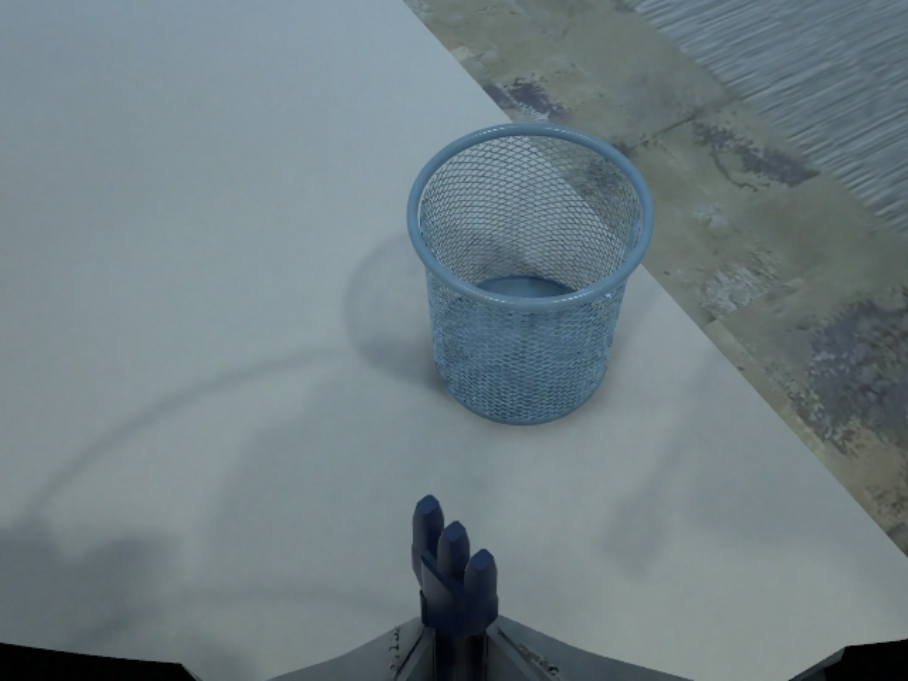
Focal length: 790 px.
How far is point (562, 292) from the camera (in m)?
0.379
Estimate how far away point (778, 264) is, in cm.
170.3
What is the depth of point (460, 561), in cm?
7.4
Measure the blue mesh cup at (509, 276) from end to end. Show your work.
True size: about 12.2 cm
Endpoints: (464, 407), (561, 126)
Size in pixels = sqrt((561 - 464)^2 + (407 - 126)^2) = 297 px
